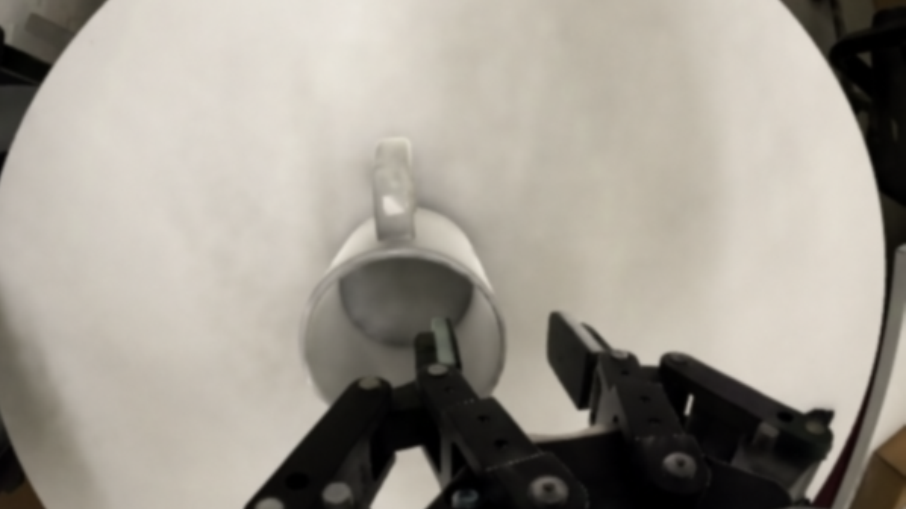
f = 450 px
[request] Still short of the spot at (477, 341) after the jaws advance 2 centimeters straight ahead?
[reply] Yes
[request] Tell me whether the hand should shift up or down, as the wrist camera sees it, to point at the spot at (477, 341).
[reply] Down
